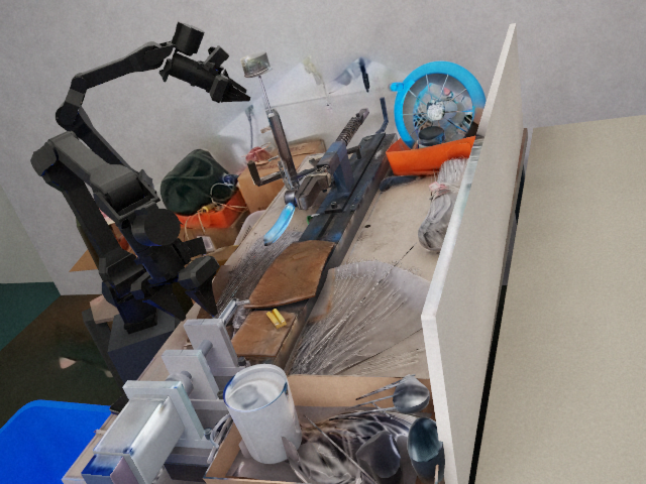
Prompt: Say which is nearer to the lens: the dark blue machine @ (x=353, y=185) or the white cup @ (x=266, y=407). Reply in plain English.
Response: Between the dark blue machine @ (x=353, y=185) and the white cup @ (x=266, y=407), the lens is nearest to the white cup.

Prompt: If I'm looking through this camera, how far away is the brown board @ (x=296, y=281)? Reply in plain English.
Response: The depth of the brown board @ (x=296, y=281) is 4.0 ft.

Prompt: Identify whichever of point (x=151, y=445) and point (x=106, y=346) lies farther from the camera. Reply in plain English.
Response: Of the pair point (x=151, y=445) and point (x=106, y=346), the one farther out is point (x=106, y=346).

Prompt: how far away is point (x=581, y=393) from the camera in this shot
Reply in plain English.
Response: The image puts point (x=581, y=393) at a depth of 2.9 ft.

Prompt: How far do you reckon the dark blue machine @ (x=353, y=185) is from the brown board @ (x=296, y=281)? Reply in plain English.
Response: As the crow flies, the dark blue machine @ (x=353, y=185) to the brown board @ (x=296, y=281) is 1.4 ft.

